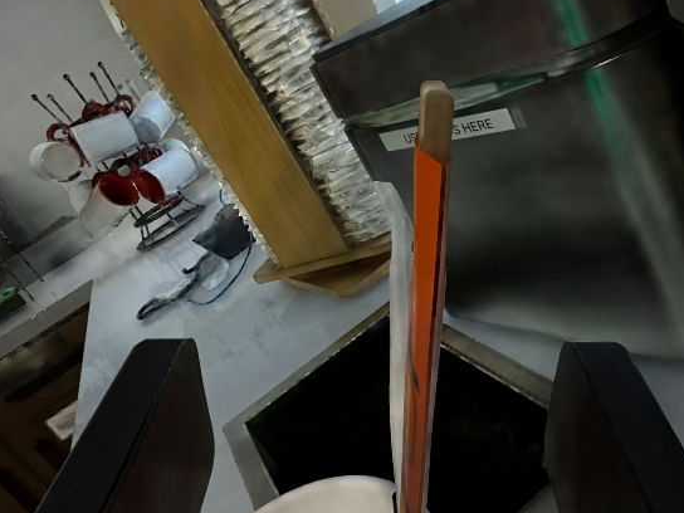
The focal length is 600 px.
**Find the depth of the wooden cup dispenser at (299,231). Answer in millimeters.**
618 millimeters

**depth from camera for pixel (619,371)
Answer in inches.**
2.5 inches

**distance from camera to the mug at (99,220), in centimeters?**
132.4 centimeters

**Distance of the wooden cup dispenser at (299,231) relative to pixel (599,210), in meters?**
0.377 meters

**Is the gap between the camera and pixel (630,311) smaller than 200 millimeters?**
no

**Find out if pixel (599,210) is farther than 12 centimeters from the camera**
yes

